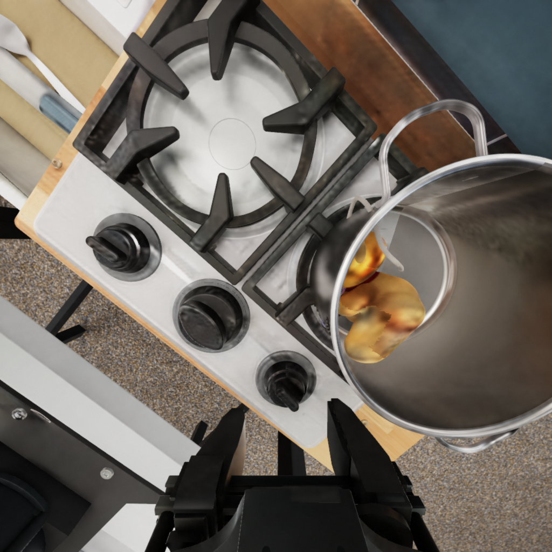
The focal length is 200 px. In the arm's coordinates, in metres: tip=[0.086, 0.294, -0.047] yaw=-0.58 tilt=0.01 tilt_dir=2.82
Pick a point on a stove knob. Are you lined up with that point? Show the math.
Stove knob: at (283, 387)
Going straight down, the gripper lands at: (285, 384)
Gap right in the picture ≈ -0.001 m
Gap up in the picture ≈ 0.000 m
Picture right, in the arm's axes = (cos(yaw), sin(yaw)) = (cos(-0.58), sin(-0.58)) = (0.836, -0.548)
Picture up, in the arm's axes = (-sin(yaw), cos(yaw)) = (0.548, 0.836)
Move = gap right × picture right + gap up × picture up = -0.001 × (0.836, -0.548) + 0.000 × (0.548, 0.836) = (-0.001, 0.001) m
Target = tip + move = (0.086, 0.294) + (-0.001, 0.001) = (0.085, 0.295) m
Length of the move = √((-0.001)² + 0.001²) = 0.001 m
Lined up (within 0.02 m)? 0.001 < 0.02, so yes
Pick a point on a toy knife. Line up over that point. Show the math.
Toy knife: at (63, 111)
Going straight down, the gripper lands at: (285, 384)
Gap right in the picture ≈ -0.244 m
Gap up in the picture ≈ 0.245 m
Picture right, in the arm's axes = (cos(yaw), sin(yaw)) = (cos(-0.58), sin(-0.58)) = (0.836, -0.548)
Picture up, in the arm's axes = (-sin(yaw), cos(yaw)) = (0.548, 0.836)
Move = gap right × picture right + gap up × picture up = -0.244 × (0.836, -0.548) + 0.245 × (0.548, 0.836) = (-0.070, 0.339) m
Target = tip + move = (0.086, 0.294) + (-0.070, 0.339) = (0.016, 0.633) m
Length of the move = √((-0.070)² + 0.339²) = 0.346 m
Lined up before the move (within 0.02 m)? 0.346 ≥ 0.02, so no
